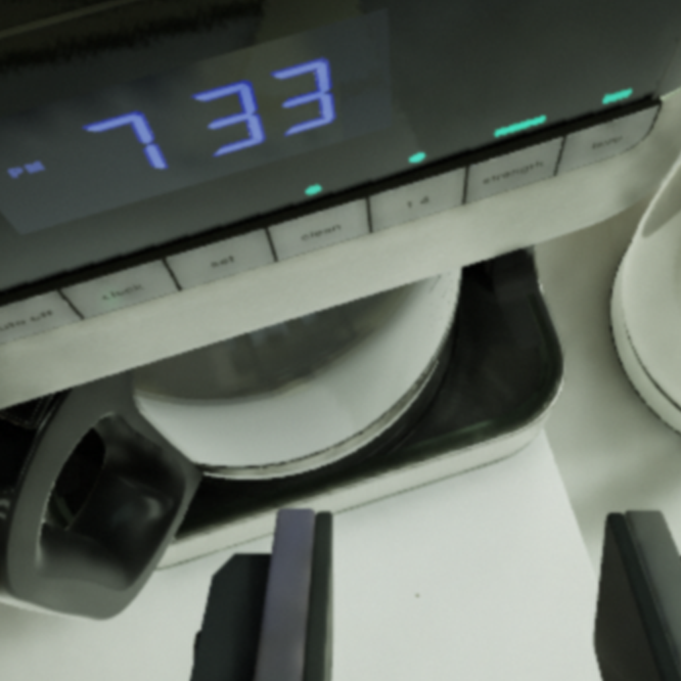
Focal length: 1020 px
Say which is more distant from the camera: the spot at pixel (451, 343) or the spot at pixel (63, 384).
The more distant is the spot at pixel (451, 343).

Which is at less depth: the spot at pixel (177, 349) or the spot at pixel (603, 337)?
The spot at pixel (177, 349) is closest.

Checking: how far is the spot at pixel (378, 280) from my camera right now? (in cm)
It's roughly 19.3 cm from the lens.

Compared with the spot at pixel (196, 245), is the spot at pixel (118, 470) closer to the camera?
Nope.

What's the 3D distance the spot at pixel (118, 470) to the spot at pixel (63, 384)? (in cm)
It's about 15.0 cm.

